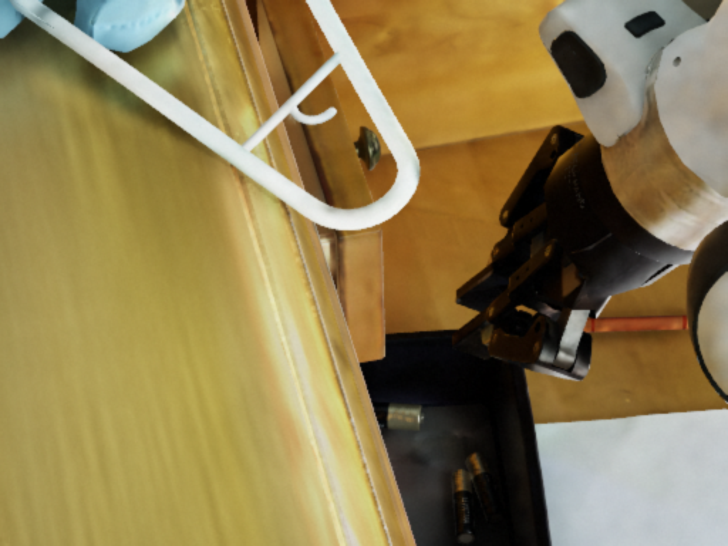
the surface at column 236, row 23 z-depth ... 1.12 meters
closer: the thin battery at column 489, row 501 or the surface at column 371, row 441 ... the surface at column 371, row 441
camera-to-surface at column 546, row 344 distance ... 1.27 meters
